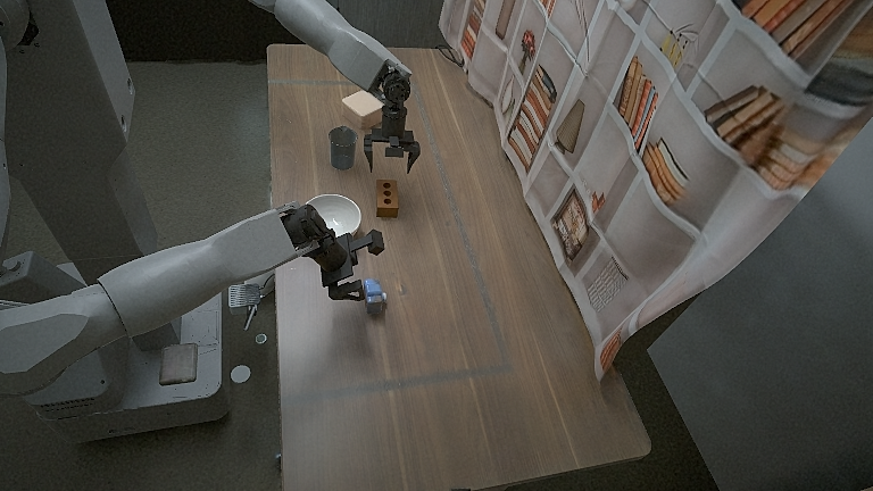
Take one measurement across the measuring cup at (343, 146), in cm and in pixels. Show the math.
Actual span ≈ 12.1 cm
Endpoints: (343, 125), (343, 170)
Span in pixels = 170 − 125 = 45 px
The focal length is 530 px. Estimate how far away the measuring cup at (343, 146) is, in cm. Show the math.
Depth = focal length × actual span / span in pixels = 530 × 12.1 / 45 = 142.5 cm
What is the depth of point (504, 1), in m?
1.540
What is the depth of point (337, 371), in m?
1.088
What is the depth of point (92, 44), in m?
0.897
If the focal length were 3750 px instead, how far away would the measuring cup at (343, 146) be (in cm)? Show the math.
Depth = focal length × actual span / span in pixels = 3750 × 12.1 / 45 = 1008.3 cm
